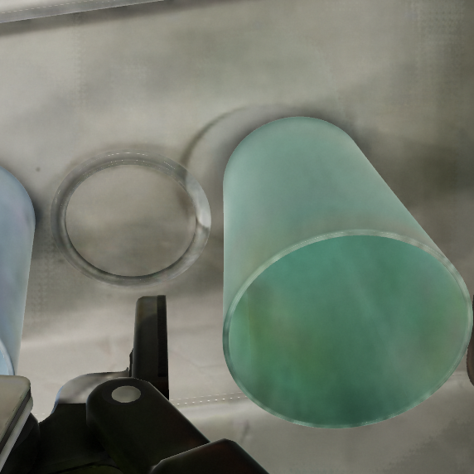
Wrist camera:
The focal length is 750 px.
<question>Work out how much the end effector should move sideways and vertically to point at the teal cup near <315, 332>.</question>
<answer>right: 0.2 cm, down: 0.8 cm</answer>
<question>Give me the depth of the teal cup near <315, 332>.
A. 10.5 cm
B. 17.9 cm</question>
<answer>B</answer>
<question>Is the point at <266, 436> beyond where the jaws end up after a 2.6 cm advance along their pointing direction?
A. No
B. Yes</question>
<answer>B</answer>
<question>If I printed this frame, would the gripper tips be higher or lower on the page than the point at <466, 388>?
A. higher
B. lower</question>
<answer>A</answer>
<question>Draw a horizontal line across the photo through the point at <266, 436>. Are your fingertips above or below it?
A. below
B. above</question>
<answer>B</answer>
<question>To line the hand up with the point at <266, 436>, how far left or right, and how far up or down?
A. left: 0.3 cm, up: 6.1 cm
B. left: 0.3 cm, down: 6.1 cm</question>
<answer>B</answer>
